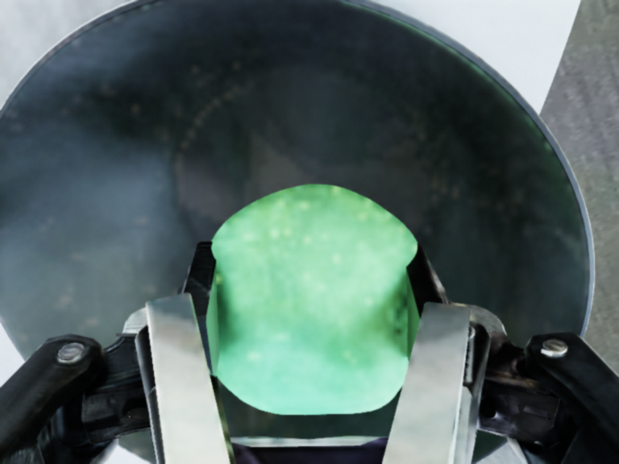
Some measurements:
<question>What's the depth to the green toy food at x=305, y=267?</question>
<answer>0.161 m</answer>
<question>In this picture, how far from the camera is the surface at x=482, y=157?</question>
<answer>0.210 m</answer>
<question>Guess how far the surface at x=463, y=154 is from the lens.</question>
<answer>0.217 m</answer>
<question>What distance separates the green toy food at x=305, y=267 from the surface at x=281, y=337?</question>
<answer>0.018 m</answer>
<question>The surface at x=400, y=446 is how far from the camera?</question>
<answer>0.106 m</answer>
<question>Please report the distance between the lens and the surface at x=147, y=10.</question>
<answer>0.159 m</answer>
